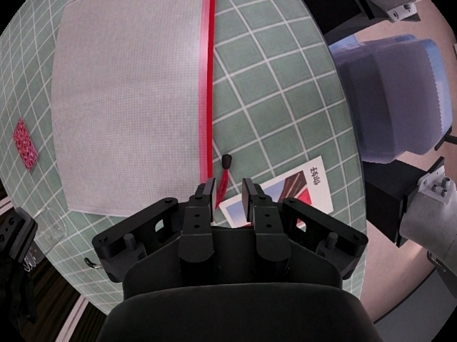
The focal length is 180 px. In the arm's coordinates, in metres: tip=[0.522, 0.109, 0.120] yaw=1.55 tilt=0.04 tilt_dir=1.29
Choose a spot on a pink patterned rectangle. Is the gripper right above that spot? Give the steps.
Pink patterned rectangle: at (27, 148)
Spot straight below the gripper: (226, 171)
Offset right in the picture ≈ -0.350 m
Offset up in the picture ≈ 0.043 m
Picture right, in the arm's axes = (cos(yaw), sin(yaw)) = (cos(1.55), sin(1.55)) = (0.021, 1.000)
Picture up, in the arm's axes = (-sin(yaw), cos(yaw)) = (-1.000, 0.021)
Move = offset right × picture right + offset up × picture up = -0.350 × (0.021, 1.000) + 0.043 × (-1.000, 0.021) = (-0.050, -0.349) m
Target = tip + move = (0.522, 0.109) + (-0.050, -0.349) = (0.472, -0.240) m
Length of the move = √((-0.050)² + (-0.349)²) = 0.353 m
Lined up (within 0.02 m)? 0.353 ≥ 0.02, so no
